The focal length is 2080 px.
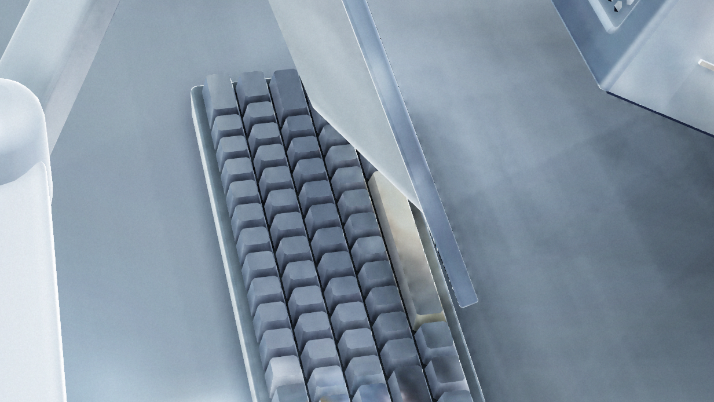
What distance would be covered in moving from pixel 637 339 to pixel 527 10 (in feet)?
0.950

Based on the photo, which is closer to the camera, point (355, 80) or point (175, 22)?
point (355, 80)

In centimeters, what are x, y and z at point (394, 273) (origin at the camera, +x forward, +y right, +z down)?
(104.7, 1.9, 3.6)

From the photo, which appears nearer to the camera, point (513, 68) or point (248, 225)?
point (248, 225)

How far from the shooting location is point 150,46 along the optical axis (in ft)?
4.030

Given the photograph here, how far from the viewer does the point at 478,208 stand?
1117 mm

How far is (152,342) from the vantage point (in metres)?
1.036

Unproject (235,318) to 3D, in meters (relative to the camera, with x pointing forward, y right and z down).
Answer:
(1.045, -0.061, 0.059)

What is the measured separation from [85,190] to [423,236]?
0.191 meters

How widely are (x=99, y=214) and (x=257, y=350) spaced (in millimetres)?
154

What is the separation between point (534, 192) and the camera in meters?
1.127

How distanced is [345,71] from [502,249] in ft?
0.644

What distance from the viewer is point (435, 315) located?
101.3 centimetres

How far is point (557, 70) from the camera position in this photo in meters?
1.212

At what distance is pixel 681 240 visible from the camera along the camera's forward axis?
1097 mm

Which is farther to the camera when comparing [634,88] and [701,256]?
[701,256]

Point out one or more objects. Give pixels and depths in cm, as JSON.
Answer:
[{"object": "monitor", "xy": [345, 87], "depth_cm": 94.7}]

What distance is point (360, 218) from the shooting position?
106.5 centimetres
